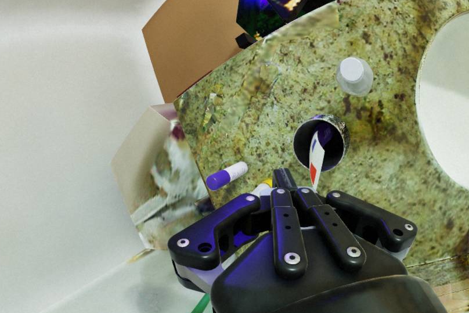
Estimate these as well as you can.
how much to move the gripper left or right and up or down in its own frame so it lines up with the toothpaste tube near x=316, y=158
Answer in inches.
2.8 inches right and 0.9 inches down
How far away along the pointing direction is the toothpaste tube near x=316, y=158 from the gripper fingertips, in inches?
approximately 4.4 inches
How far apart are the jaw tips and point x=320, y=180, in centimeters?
approximately 27.6 centimeters
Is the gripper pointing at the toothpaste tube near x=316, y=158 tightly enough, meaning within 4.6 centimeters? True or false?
false
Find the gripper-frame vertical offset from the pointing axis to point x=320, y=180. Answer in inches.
4.3 inches down
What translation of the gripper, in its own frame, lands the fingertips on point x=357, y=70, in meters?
0.094 meters right, 0.097 meters up and 0.064 meters forward
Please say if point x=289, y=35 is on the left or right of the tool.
right
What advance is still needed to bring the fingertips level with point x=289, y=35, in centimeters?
approximately 27.8 centimeters
